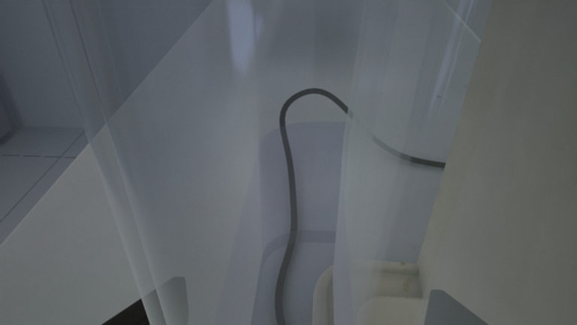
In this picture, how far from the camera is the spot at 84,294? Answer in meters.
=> Estimated at 0.322 m.
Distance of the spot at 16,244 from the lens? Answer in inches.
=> About 14.4 in.
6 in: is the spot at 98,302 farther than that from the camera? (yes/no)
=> Yes.
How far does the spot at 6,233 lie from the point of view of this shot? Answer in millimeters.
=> It's roughly 1513 mm from the lens.
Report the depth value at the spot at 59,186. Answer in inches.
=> The depth is 17.1 in.
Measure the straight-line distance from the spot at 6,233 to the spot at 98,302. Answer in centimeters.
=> 149.0 cm
